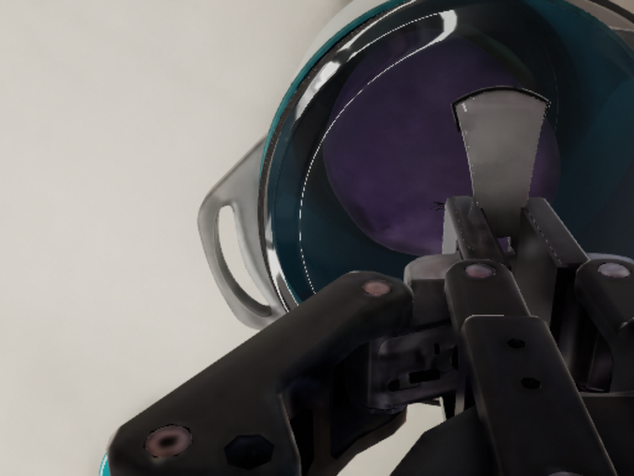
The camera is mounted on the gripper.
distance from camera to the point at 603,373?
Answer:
about 5.1 in
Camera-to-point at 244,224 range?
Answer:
about 8.1 in
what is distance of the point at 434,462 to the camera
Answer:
about 3.5 in
